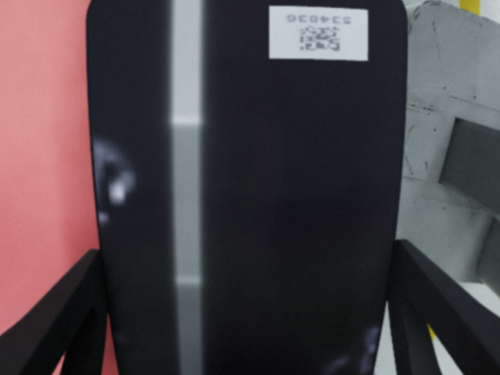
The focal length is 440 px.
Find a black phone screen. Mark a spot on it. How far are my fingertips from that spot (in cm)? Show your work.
Where the fingertips would meet: pixel (248, 262), depth ~ 11.1 cm
Black phone screen: pixel (237, 206), depth ~ 10.4 cm
Ahead = object depth - fingertip depth = 10.4 - 11.1 = -0.7 cm
Right of the fingertips ~ -0.3 cm
Down from the fingertips ~ -1.5 cm
Total distance = sqrt(ahead**2 + right**2 + down**2) = sqrt((-0.7)**2 + (-0.3)**2 + (-1.5)**2) = 1.7 cm
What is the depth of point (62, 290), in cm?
8.7
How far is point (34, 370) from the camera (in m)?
0.07
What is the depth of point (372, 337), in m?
0.11
